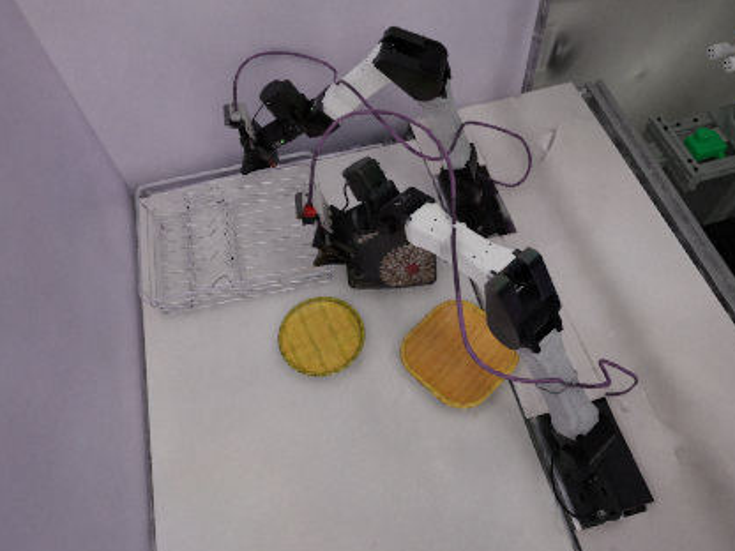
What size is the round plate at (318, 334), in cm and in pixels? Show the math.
Actual size ≈ 18.2 cm
Edges: (277, 336), (365, 336)
Size in the image = 365 - 277 = 88 px
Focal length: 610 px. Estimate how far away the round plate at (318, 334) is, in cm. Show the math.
Depth = focal length × actual size / size in the image = 610 × 18.2 / 88 = 126.2 cm
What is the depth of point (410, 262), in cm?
133.6
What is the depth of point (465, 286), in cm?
130.3
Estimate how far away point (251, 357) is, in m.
1.259
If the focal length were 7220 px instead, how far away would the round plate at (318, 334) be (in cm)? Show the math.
Depth = focal length × actual size / size in the image = 7220 × 18.2 / 88 = 1493.2 cm
